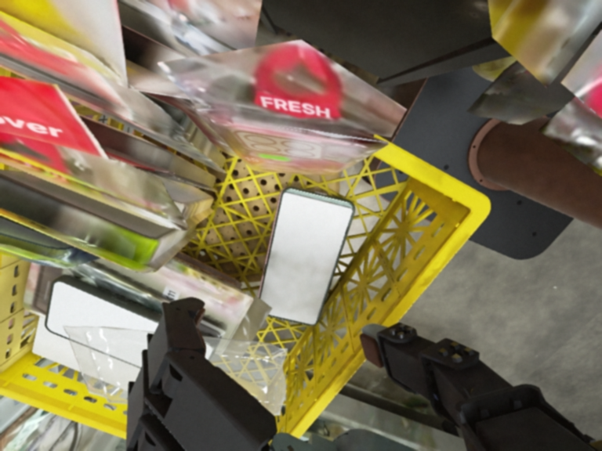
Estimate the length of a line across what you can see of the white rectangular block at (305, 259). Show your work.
True size ≈ 7.4 cm
Opposite edges: (271, 251), (333, 266)
Apparent size = √((333 − 271)² + (266 − 251)²) = 64 px
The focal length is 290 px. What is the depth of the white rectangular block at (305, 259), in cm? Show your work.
Depth = focal length × true size ÷ apparent size = 290 × 7.4 ÷ 64 = 33.5 cm
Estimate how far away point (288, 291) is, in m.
0.348
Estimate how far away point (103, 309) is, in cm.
27.9
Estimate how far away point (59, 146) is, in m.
0.136
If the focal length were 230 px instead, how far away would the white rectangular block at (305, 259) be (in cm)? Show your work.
Depth = focal length × true size ÷ apparent size = 230 × 7.4 ÷ 64 = 26.6 cm
